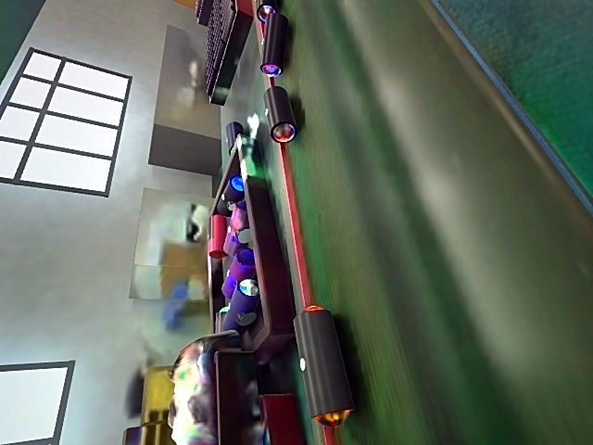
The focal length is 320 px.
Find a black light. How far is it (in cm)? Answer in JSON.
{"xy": [316, 322], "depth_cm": 33.6}
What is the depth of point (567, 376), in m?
0.17
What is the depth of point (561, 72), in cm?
18.7
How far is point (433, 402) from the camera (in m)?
0.24
